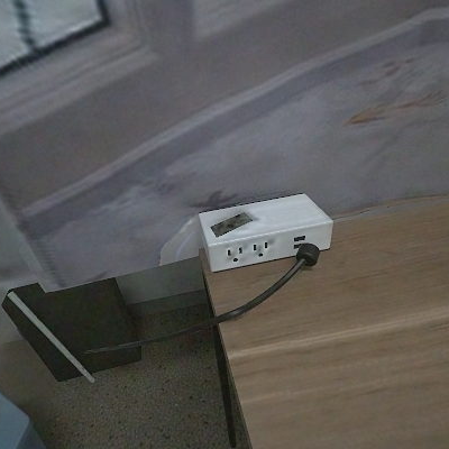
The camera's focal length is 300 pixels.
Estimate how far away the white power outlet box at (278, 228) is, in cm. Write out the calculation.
Physical span ≈ 14.3 cm
Edges: (203, 243), (329, 218)
Span in the image = √((329 − 203)² + (243 − 218)²) = 128 px
Distance = focal length × physical span ÷ span in the image = 300 × 14.3 ÷ 128 = 33.5 cm
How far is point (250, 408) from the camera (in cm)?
21.4
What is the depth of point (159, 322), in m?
1.36
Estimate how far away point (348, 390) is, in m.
0.22
